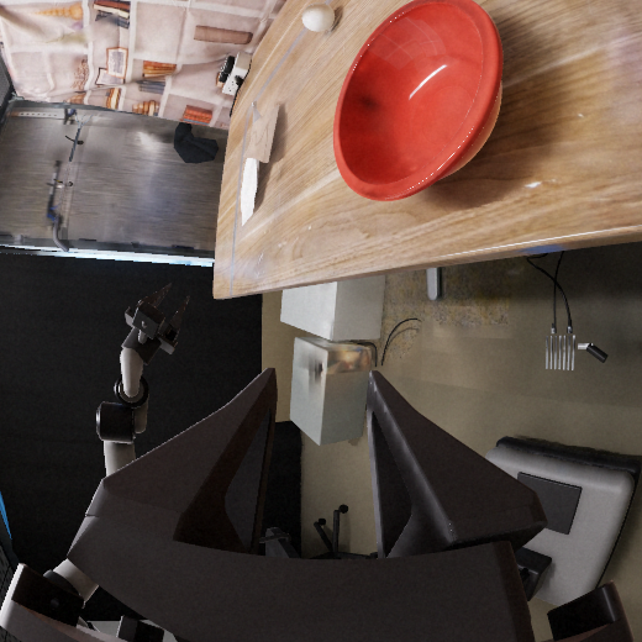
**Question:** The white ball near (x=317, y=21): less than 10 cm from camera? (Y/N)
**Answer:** N

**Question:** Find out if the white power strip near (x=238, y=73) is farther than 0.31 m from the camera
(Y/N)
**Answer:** Y

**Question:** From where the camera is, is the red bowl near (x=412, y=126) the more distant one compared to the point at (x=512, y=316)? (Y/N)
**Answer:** N

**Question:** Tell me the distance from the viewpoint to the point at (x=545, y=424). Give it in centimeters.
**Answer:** About 85.8 cm from the camera.

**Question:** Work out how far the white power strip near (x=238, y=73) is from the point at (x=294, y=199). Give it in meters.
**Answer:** I'd say 0.673 m.

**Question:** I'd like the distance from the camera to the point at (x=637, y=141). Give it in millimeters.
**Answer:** It's about 89 mm away.

